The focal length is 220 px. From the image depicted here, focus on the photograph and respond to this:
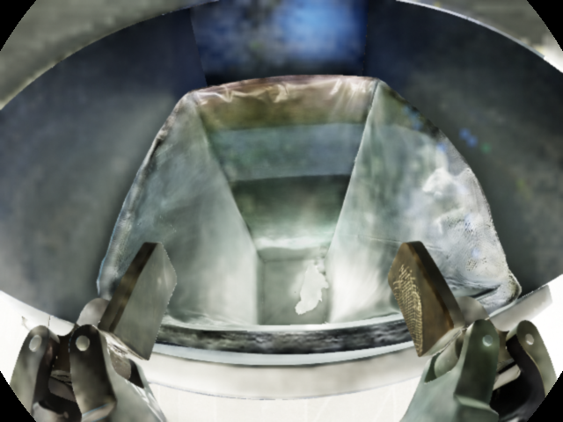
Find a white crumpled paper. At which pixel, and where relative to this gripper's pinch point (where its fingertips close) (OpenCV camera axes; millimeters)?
(313, 280), offset (111, 229, 659)

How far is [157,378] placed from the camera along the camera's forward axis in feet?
0.30

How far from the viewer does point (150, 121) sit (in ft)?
0.91

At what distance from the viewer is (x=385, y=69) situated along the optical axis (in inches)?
14.40

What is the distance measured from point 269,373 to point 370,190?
0.36 metres

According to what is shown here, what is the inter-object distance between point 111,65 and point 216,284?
0.39m

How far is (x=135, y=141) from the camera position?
24.4 centimetres

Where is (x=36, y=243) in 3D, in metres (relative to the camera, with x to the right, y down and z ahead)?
(-0.195, 0.026, 0.098)

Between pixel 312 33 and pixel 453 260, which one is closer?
pixel 453 260

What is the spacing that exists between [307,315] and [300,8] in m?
0.89

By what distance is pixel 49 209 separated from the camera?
0.12 meters

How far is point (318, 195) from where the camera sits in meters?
0.57

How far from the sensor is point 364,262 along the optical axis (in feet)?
1.35

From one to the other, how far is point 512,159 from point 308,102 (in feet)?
1.11

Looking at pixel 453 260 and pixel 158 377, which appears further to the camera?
pixel 453 260

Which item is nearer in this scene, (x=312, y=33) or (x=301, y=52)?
(x=312, y=33)

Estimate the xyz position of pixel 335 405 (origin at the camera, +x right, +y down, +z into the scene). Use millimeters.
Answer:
(180, 647, 525)

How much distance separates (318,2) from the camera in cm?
33.9
